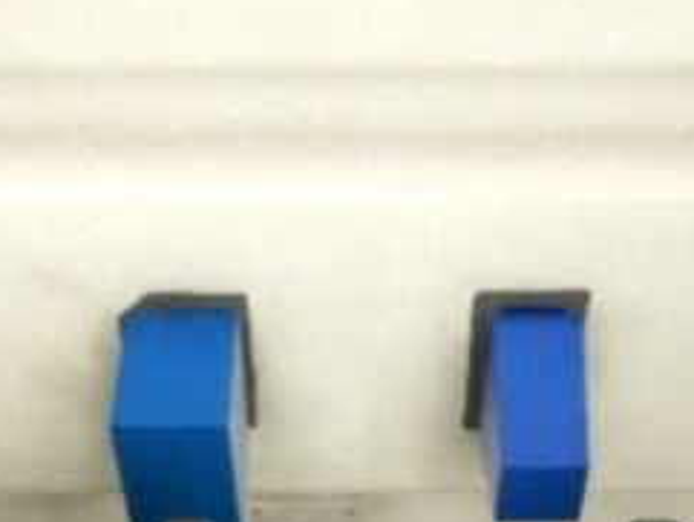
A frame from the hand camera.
Query: 8 cm: is the point at (280,356) farther than that from the camera? Answer yes or no.
Result: yes
Query: camera to the small blue upright block seen at (525,408) distance pls
(Unit: centimetres)
Result: 14.2 cm
Query: The point at (38,465) from the small blue upright block seen at (525,408), distance? (Unit: centimetres)
Result: 6.2 cm
Query: Determine whether the point at (496,318) is located at a distance greater than 6 cm from the camera. Answer yes or no.
Result: yes
Query: What distance separates the point at (424,82) from the camera? (Unit: centimetres)
Result: 13.8 cm
Query: At what distance from the camera does the point at (522,312) appear? (Unit: centimetres)
Result: 14.9 cm
